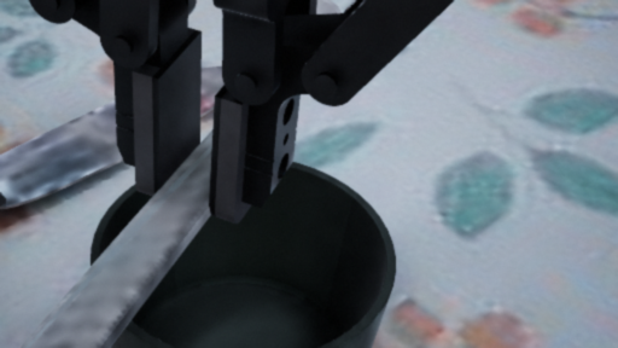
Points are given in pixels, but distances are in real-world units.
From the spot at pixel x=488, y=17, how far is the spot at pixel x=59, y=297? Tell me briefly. About 0.219 m, straight-line.
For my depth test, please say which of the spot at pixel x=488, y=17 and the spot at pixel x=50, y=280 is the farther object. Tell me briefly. I'd go with the spot at pixel x=488, y=17.
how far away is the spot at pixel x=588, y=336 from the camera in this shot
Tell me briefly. That's 0.381 m.
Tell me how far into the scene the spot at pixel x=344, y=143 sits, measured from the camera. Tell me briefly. 0.444 m or so.
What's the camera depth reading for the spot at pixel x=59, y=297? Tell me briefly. Somewhere near 0.379 m.
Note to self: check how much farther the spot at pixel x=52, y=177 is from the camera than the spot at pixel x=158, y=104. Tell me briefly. Looks like 0.123 m.
